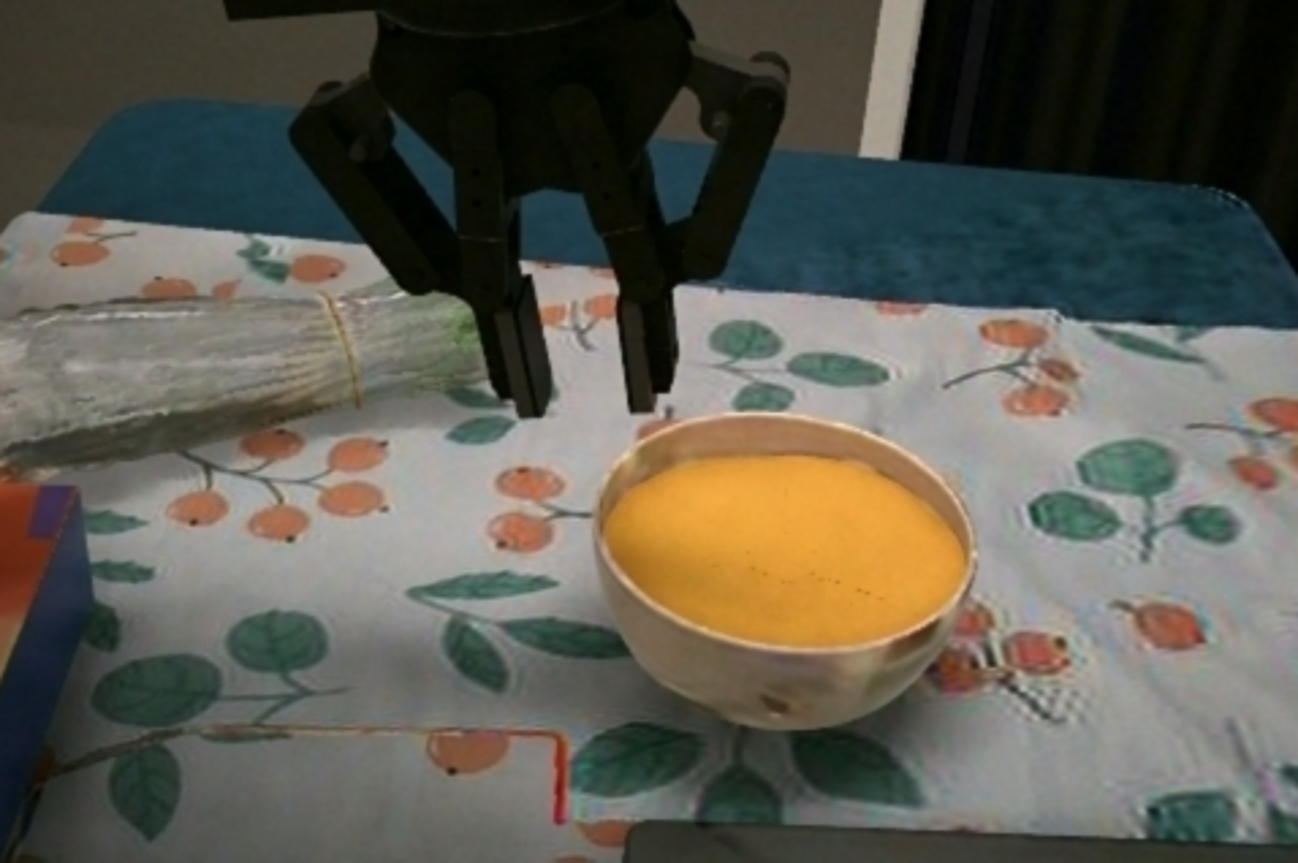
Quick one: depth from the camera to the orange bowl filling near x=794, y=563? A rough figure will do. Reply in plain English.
The camera's distance to the orange bowl filling near x=794, y=563 comes out to 0.53 meters.
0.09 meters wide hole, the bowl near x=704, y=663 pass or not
no
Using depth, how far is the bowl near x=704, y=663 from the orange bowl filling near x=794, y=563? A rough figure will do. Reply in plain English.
The Euclidean distance from the bowl near x=704, y=663 to the orange bowl filling near x=794, y=563 measures 0.06 meters.
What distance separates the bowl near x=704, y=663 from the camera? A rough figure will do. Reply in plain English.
The camera's distance to the bowl near x=704, y=663 comes out to 0.48 meters.
